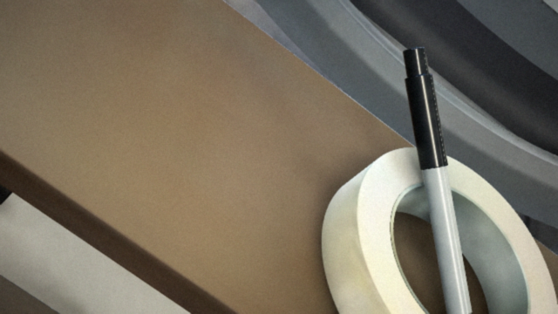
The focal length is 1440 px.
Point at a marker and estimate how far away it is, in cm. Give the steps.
Position in the image: (445, 245)
Edge pixels: (435, 243), (459, 239)
Size in the image = √((459 − 435)² + (243 − 239)²) = 24 px
Actual size ≈ 1.0 cm
Depth = focal length × actual size / size in the image = 1440 × 1.0 / 24 = 60.0 cm
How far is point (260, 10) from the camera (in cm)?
203.8
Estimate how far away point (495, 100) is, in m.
1.426
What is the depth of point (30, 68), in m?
0.543
